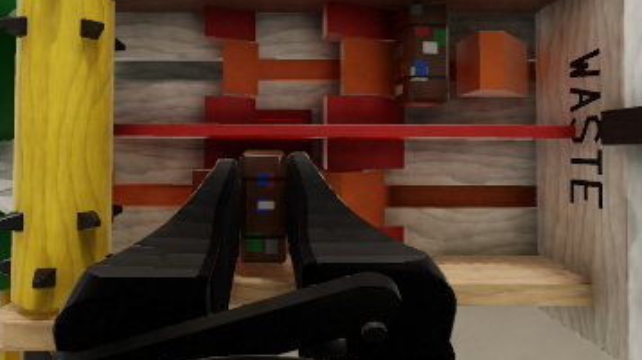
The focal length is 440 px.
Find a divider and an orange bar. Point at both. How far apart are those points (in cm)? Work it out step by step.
Divider: pixel (382, 134), depth ≈ 14.0 cm
Orange bar: pixel (356, 65), depth ≈ 15.8 cm
Offset across the image ≈ 2.5 cm
Depth offset = 15.8 − 14.0 = 1.8 cm
Total distance = √(offset across the image² + depth offset²) = √(2.5² + 1.8²) = 3.1 cm
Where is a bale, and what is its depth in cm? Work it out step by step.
Position in the image: (425, 80)
Edge pixels: (420, 0), (420, 106)
Size in the image = 106 − 0 = 106 px
Physical size ≈ 3.7 cm
Depth = focal length × physical size / size in the image = 440 × 3.7 / 106 = 15.4 cm
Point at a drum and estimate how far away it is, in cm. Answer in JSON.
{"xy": [78, 139], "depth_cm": 10.8}
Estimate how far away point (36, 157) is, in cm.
10.5
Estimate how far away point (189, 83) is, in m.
0.166
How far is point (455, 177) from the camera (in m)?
0.165
